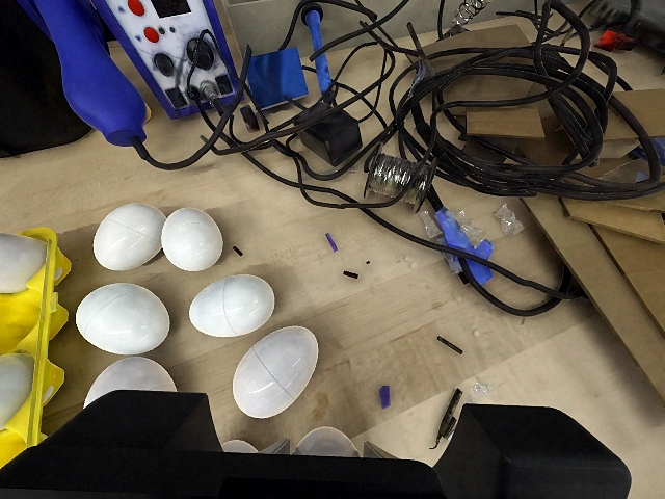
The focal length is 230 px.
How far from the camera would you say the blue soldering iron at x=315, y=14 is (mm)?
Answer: Approximately 303 millimetres.
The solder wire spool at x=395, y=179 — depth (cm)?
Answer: That's 20.8 centimetres.
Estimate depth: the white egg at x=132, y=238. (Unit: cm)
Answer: It's about 18.4 centimetres away.
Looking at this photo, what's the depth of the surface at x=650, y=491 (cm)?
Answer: Its depth is about 14.7 centimetres.
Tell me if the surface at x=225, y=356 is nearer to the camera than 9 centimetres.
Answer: No.
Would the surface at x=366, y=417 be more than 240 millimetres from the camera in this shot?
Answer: No.
